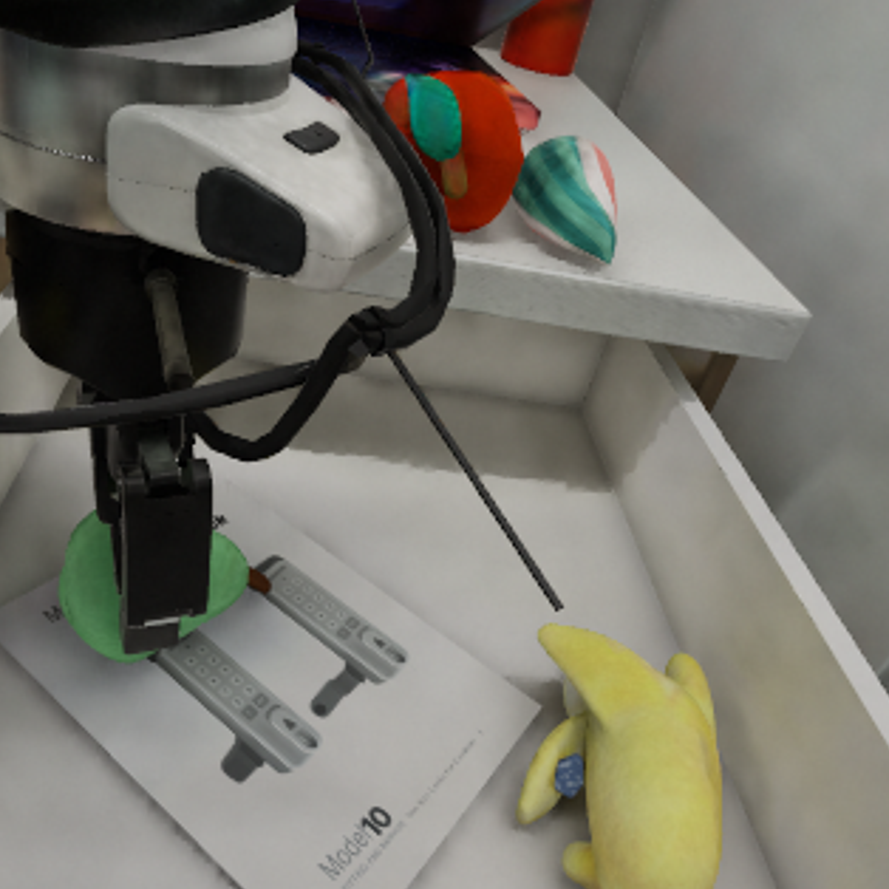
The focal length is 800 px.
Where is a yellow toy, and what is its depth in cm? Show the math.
Location: (649, 876)
Opposite edges: (526, 770), (721, 794)
Size in pixels = √((721 - 526)² + (794 - 770)²) = 196 px
Real size ≈ 7.3 cm
Distance = focal length · real size / size in pixels = 800 · 7.3 / 196 = 29.8 cm
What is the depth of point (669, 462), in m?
0.47
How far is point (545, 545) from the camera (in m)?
0.48
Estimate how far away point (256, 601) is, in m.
0.40
